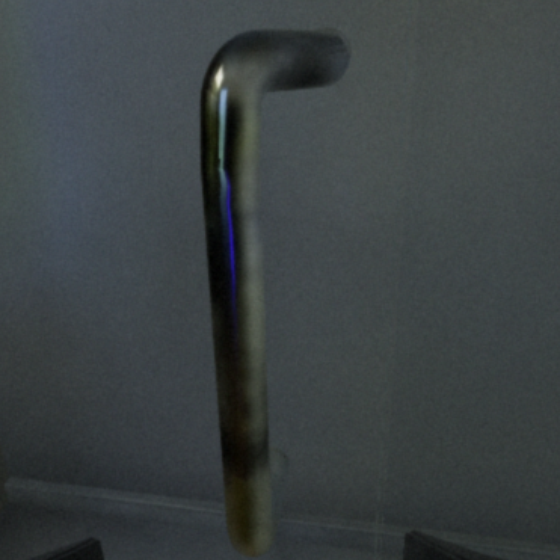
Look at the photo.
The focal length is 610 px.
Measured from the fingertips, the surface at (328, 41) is 15.5 cm away.
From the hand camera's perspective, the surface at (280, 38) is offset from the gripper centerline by 10.9 cm up.
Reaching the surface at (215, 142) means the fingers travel 1.2 cm left, 8.1 cm up and 7.7 cm forward.
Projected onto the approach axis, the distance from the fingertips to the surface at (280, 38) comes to 9.3 cm.
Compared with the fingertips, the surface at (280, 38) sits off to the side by 0.8 cm right.
